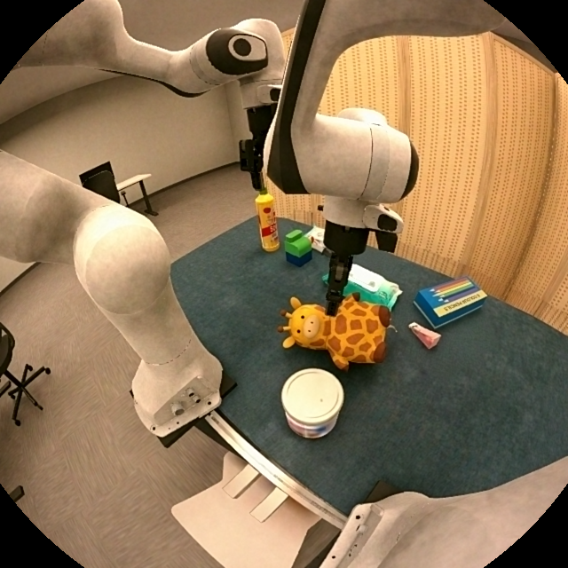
The vector from the blue box @ (445,310) to the yellow bottle @ (269,238) has a length of 23.3 in.
The z-distance from the camera to the pink block @ (431,339) is 17.8 in.
The distance of the plush giraffe toy @ (366,338) from the round can @ (316,430) is about 7.4 in.
The estimated depth of the plush giraffe toy @ (366,338) from the camera is 16.4 in.
